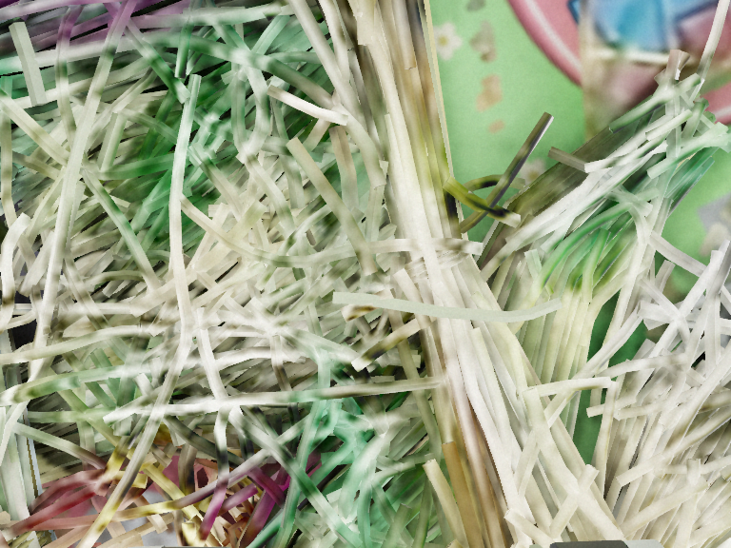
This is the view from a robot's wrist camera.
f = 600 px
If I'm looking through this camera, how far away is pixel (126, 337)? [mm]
About 177mm.

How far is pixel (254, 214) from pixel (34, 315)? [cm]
Close to 7.2cm.

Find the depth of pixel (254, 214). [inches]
Maybe 6.9in.

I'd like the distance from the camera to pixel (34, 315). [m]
Pixel (34, 315) sits about 0.177m away.

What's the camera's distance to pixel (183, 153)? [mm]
176mm or so.

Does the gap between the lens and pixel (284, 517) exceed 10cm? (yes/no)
yes

